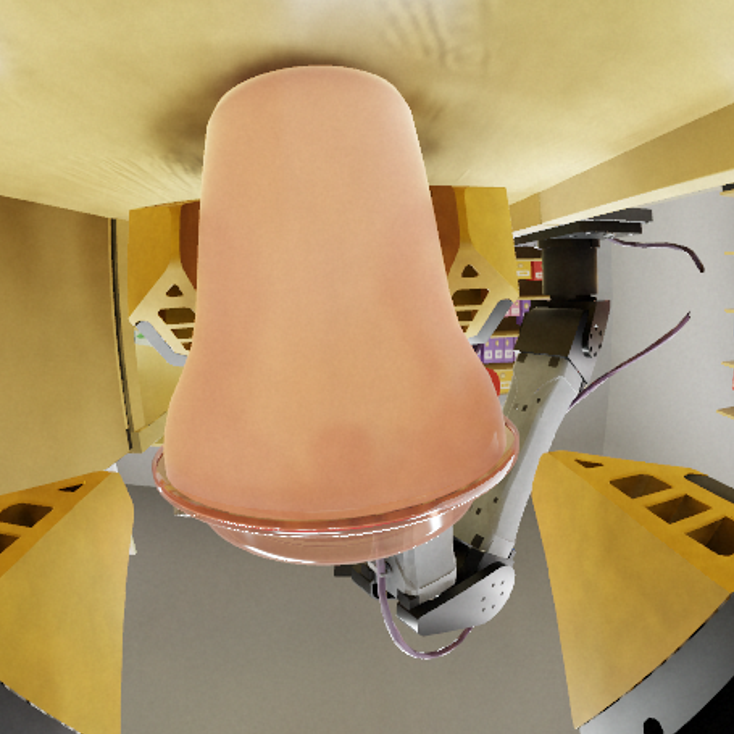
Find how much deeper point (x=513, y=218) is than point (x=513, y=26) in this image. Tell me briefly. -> Just about 8.1in.
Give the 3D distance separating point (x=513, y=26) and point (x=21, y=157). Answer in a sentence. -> I get 5.5in.
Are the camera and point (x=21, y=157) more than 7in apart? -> Nope.
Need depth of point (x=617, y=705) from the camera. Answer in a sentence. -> Its depth is about 2.2in.
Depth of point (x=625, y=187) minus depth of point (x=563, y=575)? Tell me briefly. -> Around 2.2in deeper.
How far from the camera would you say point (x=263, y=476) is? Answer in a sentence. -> It's about 2.7in away.
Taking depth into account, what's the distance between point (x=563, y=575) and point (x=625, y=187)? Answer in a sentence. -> It comes to 5.4in.
